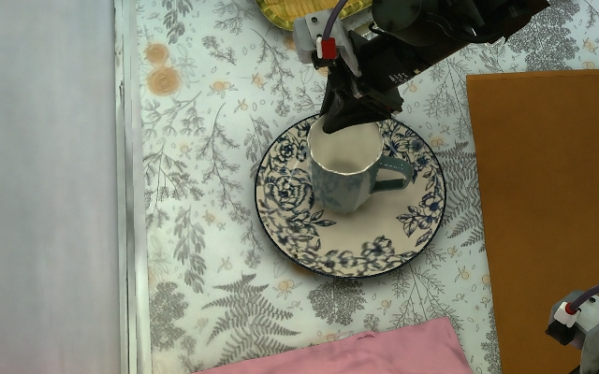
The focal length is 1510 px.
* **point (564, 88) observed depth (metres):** 1.80
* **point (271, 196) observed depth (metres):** 1.72
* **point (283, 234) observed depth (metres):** 1.69
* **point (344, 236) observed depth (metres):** 1.70
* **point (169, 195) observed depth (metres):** 1.73
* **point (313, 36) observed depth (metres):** 1.51
